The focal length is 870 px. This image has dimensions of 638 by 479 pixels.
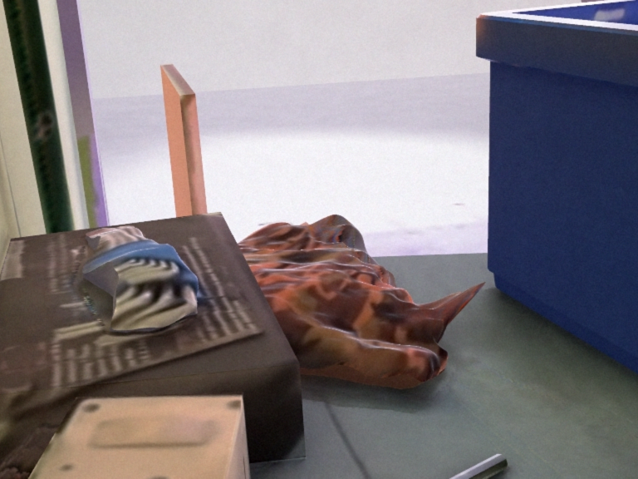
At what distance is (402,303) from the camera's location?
1.671ft

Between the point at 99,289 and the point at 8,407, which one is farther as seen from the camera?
the point at 99,289

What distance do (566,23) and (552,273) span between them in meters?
0.143

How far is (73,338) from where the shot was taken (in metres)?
0.423

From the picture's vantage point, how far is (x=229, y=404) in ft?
1.140

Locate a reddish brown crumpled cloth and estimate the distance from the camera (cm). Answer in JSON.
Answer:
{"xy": [309, 263], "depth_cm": 58.0}

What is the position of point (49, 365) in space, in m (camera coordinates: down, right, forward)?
(0.058, -0.125, 0.397)

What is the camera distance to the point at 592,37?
0.431 meters

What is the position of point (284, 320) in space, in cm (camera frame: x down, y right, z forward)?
(4.4, -1.9, 47.4)

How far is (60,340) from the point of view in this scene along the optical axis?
1.385 ft

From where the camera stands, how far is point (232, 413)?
34.1cm

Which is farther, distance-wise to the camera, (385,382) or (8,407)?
(385,382)

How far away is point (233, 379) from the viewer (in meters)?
0.385

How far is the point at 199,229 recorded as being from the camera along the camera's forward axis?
0.575 meters

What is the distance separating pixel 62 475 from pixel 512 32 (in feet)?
1.114

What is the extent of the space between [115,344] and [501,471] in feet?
0.617

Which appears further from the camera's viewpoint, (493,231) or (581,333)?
(493,231)

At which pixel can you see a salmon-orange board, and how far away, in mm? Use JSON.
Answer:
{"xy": [175, 104], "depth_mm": 700}

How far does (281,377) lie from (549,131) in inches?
8.44
